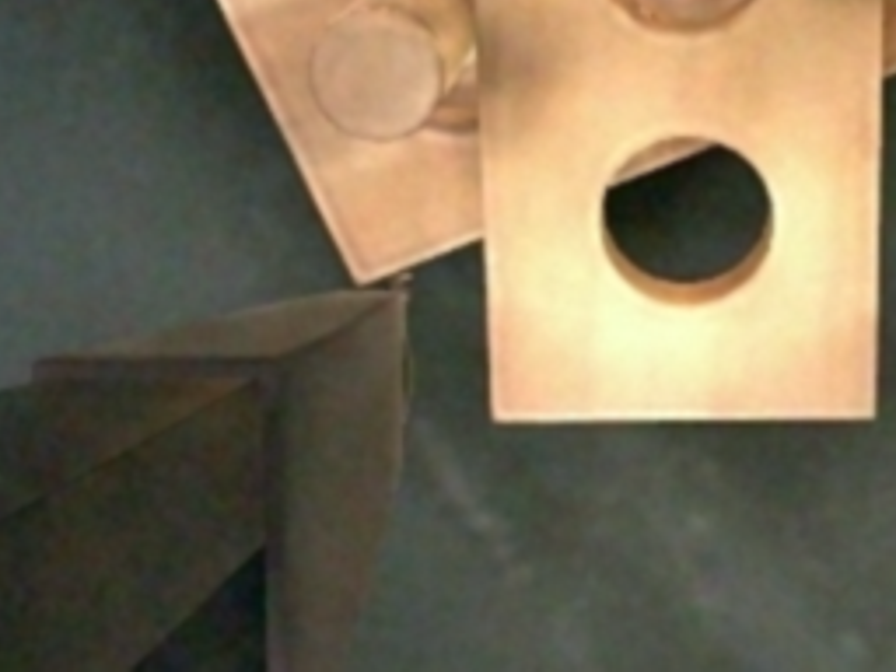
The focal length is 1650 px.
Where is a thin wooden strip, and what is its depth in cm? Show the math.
Position in the image: (582, 78)
Edge pixels: (476, 43), (881, 43)
Size in the image = 881 - 476 = 405 px
Actual size ≈ 2.8 cm
Depth = focal length * actual size / size in the image = 1650 * 2.8 / 405 = 11.4 cm
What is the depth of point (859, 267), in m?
0.12
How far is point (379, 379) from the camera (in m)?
0.10
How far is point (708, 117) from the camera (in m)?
0.12
